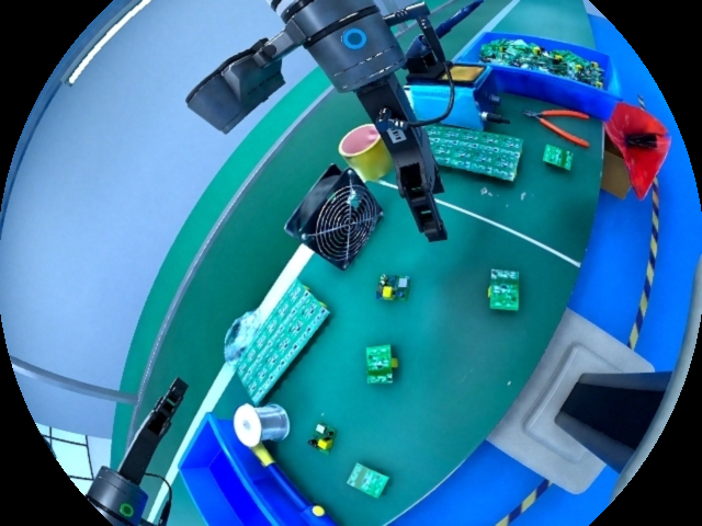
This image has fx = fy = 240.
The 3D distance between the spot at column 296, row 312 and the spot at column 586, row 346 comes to 32.4 inches.
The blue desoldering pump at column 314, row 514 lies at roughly 8.4 inches from the camera.
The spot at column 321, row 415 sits 12.1 inches from the camera.
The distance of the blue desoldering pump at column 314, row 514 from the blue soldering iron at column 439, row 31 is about 29.6 inches.
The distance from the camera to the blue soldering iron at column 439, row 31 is 9.6 inches.
